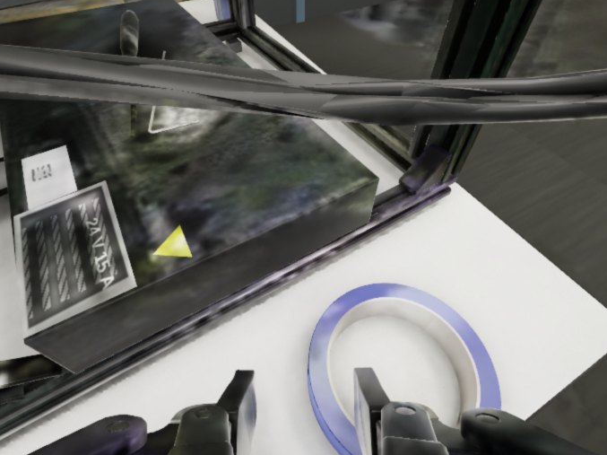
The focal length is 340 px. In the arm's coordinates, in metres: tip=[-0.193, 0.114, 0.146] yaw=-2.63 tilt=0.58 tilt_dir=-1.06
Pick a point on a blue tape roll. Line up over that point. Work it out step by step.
Blue tape roll: pixel (478, 365)
Going straight down, the gripper lands at: (303, 429)
Gap right in the image ≈ 0.093 m
Gap up in the image ≈ 0.026 m
Image right, in the arm's axes = (cos(yaw), sin(yaw)) = (cos(-2.63), sin(-2.63)) = (-0.872, -0.490)
Image up, in the arm's axes = (-sin(yaw), cos(yaw)) = (0.490, -0.872)
Move = gap right · image right + gap up · image up = 0.093 · (-0.872, -0.490) + 0.026 · (0.490, -0.872) = (-0.068, -0.068) m
New position = tip + move = (-0.193, 0.114) + (-0.068, -0.068) = (-0.261, 0.046) m
Distance to move = √((-0.068)² + (-0.068)²) = 0.096 m
Lined up to begin with (within 0.02 m)? 0.096 ≥ 0.02, so no
